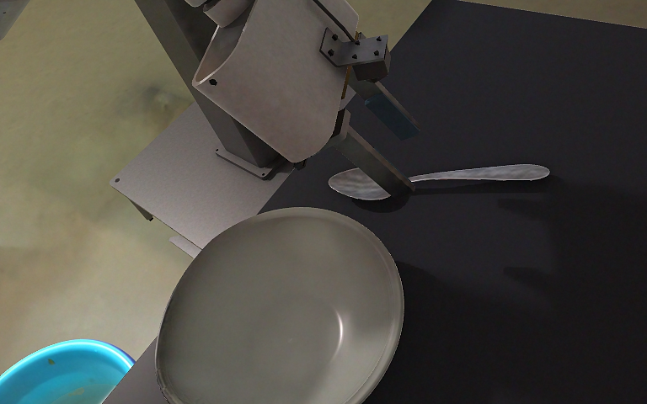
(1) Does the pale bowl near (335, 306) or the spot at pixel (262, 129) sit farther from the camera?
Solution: The pale bowl near (335, 306)
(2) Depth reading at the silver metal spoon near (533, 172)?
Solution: About 0.536 m
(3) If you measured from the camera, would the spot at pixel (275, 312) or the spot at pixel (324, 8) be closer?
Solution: The spot at pixel (324, 8)
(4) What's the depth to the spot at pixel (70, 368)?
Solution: About 1.036 m
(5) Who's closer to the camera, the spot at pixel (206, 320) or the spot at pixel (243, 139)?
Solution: The spot at pixel (206, 320)
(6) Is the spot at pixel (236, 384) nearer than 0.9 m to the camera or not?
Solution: Yes
